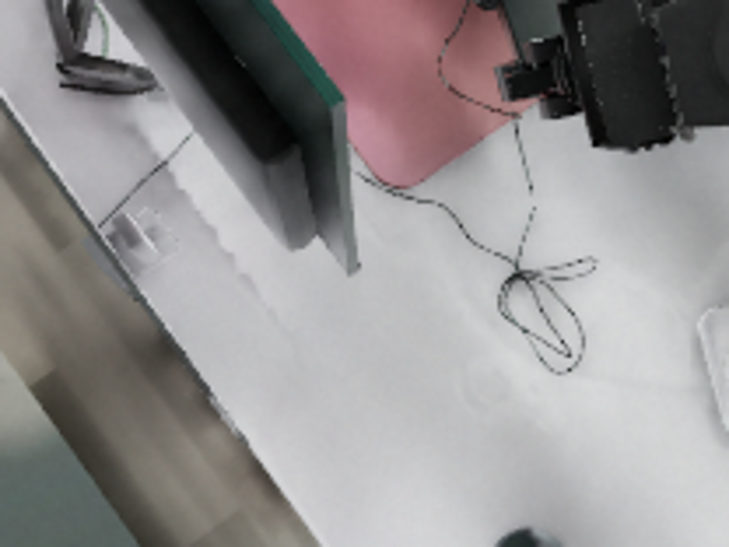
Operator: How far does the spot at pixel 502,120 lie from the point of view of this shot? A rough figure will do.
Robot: 117 cm
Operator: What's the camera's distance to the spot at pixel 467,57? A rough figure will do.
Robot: 119 cm
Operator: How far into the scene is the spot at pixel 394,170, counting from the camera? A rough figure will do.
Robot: 117 cm
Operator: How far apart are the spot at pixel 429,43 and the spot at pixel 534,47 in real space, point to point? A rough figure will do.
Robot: 32 cm
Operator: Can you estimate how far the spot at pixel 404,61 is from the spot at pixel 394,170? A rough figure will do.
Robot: 10 cm
